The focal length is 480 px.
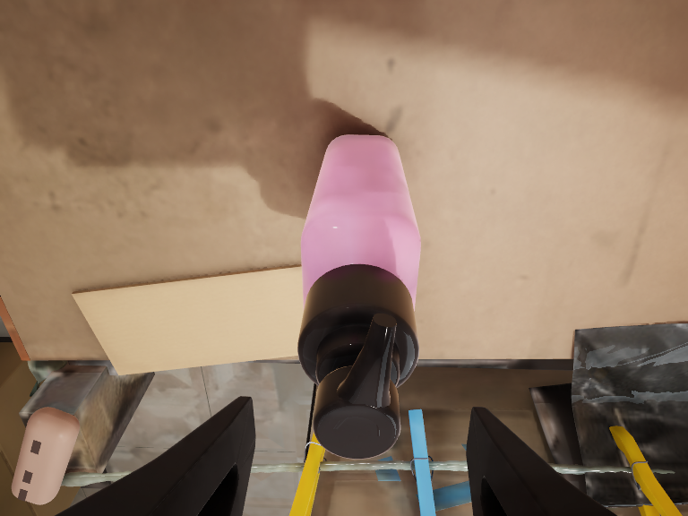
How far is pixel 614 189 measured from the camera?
25.1cm

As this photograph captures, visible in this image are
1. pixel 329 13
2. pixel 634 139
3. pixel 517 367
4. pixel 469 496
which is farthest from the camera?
pixel 517 367

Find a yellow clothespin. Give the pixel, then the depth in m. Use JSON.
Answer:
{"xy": [300, 507], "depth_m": 0.295}

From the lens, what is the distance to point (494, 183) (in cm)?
25.2

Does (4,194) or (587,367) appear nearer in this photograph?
(4,194)

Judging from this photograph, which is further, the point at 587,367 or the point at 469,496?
the point at 469,496

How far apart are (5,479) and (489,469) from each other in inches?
64.75

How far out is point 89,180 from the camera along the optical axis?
10.26 inches

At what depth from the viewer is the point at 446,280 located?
28.3cm

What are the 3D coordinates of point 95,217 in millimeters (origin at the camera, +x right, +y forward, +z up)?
(-139, 272, 23)

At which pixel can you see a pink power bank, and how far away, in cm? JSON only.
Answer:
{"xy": [59, 435], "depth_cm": 29.8}

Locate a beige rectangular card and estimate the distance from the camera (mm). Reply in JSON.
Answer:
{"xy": [269, 306], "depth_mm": 293}

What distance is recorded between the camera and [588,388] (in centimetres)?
32.2

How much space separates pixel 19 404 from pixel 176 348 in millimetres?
1414

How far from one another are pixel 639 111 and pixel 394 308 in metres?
0.180

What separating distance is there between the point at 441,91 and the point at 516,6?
4.6 centimetres

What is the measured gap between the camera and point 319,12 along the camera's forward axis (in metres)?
0.216

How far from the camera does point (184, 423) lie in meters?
1.707

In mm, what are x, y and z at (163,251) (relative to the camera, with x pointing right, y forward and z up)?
(-105, 281, 4)

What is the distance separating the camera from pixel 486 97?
0.231 metres

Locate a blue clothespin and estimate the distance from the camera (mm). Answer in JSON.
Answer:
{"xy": [423, 478], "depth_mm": 315}
